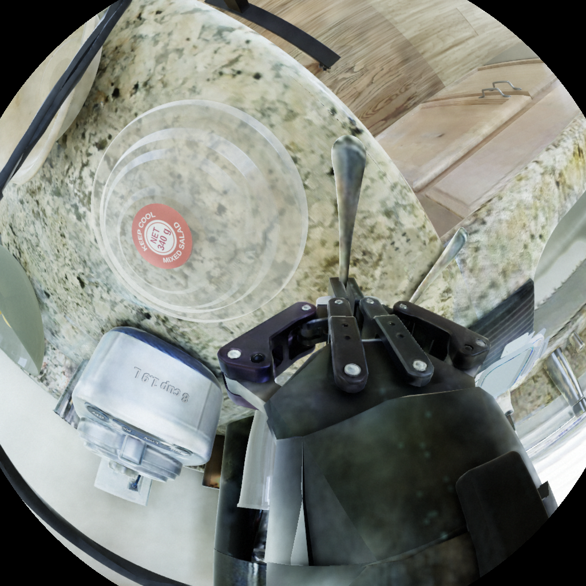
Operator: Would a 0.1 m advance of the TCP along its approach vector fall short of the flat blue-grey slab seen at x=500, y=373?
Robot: no
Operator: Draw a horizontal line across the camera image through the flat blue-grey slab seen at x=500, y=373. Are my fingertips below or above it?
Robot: above
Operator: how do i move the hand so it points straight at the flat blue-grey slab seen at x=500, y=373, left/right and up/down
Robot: 0.347 m right, then 0.190 m down
